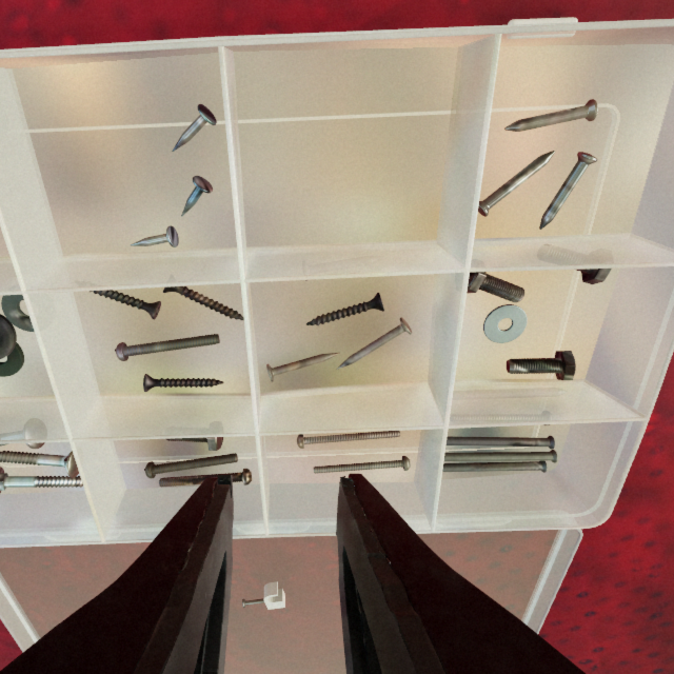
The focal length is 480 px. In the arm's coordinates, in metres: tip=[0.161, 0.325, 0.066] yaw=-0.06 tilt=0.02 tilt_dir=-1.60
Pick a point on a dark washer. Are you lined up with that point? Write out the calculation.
Dark washer: pixel (14, 363)
Going straight down, the gripper lands at: (284, 339)
Offset right in the image ≈ -0.092 m
Offset up in the image ≈ -0.008 m
Image right, in the arm's axes = (cos(yaw), sin(yaw)) = (cos(-0.06), sin(-0.06)) = (0.998, -0.060)
Image up, in the arm's axes = (-sin(yaw), cos(yaw)) = (0.060, 0.998)
Move = offset right · image right + offset up · image up = -0.092 · (0.998, -0.060) + (-0.008) · (0.060, 0.998) = (-0.092, -0.002) m
Goal = tip + move = (0.161, 0.325) + (-0.092, -0.002) = (0.069, 0.323) m
Length of the move = √((-0.092)² + (-0.002)²) = 0.092 m
Lined up (within 0.02 m)? 0.092 ≥ 0.02, so no
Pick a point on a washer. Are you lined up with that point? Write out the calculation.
Washer: pixel (519, 316)
Going straight down, the gripper lands at: (284, 339)
Offset right in the image ≈ 0.078 m
Offset up in the image ≈ 0.010 m
Image right, in the arm's axes = (cos(yaw), sin(yaw)) = (cos(-0.06), sin(-0.06)) = (0.998, -0.060)
Image up, in the arm's axes = (-sin(yaw), cos(yaw)) = (0.060, 0.998)
Move = offset right · image right + offset up · image up = 0.078 · (0.998, -0.060) + 0.010 · (0.060, 0.998) = (0.078, 0.005) m
Goal = tip + move = (0.161, 0.325) + (0.078, 0.005) = (0.239, 0.330) m
Length of the move = √(0.078² + 0.005²) = 0.078 m
Lined up (within 0.02 m)? 0.078 ≥ 0.02, so no
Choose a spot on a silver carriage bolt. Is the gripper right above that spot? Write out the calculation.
Silver carriage bolt: pixel (45, 460)
Going straight down, the gripper lands at: (284, 339)
Offset right in the image ≈ -0.088 m
Offset up in the image ≈ -0.047 m
Image right, in the arm's axes = (cos(yaw), sin(yaw)) = (cos(-0.06), sin(-0.06)) = (0.998, -0.060)
Image up, in the arm's axes = (-sin(yaw), cos(yaw)) = (0.060, 0.998)
Move = offset right · image right + offset up · image up = -0.088 · (0.998, -0.060) + (-0.047) · (0.060, 0.998) = (-0.091, -0.042) m
Goal = tip + move = (0.161, 0.325) + (-0.091, -0.042) = (0.070, 0.283) m
Length of the move = √((-0.091)² + (-0.042)²) = 0.100 m
Lined up (within 0.02 m)? 0.100 ≥ 0.02, so no
